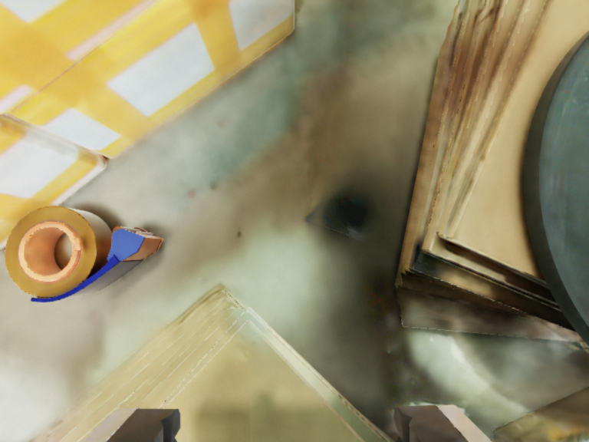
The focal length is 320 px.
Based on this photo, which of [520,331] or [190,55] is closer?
[190,55]

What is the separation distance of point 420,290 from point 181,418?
30.4 cm

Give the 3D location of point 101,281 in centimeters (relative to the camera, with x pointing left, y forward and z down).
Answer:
(24.6, 40.2, 7.7)

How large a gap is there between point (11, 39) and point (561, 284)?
0.457 meters

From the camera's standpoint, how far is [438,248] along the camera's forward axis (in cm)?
30.7

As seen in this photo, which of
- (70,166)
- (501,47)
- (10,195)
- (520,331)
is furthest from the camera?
(520,331)

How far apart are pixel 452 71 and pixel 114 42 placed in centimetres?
36.1

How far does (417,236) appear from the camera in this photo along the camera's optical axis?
0.352 metres

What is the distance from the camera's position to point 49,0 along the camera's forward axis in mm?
225

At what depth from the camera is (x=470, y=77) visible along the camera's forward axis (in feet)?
1.124

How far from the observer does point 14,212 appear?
39.2 centimetres

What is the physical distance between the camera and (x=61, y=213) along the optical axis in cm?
39.6

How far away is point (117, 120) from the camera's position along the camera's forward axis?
388 millimetres

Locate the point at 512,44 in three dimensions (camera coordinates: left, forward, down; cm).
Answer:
(-21.2, 30.6, -17.2)

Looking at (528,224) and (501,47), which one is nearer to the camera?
(528,224)

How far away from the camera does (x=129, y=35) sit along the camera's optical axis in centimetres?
29.8

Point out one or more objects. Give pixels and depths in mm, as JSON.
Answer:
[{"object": "tape dispenser", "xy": [29, 247], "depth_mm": 400}, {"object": "brown cardboard sheets", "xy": [452, 94], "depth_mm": 360}]

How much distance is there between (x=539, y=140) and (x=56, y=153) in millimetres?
482
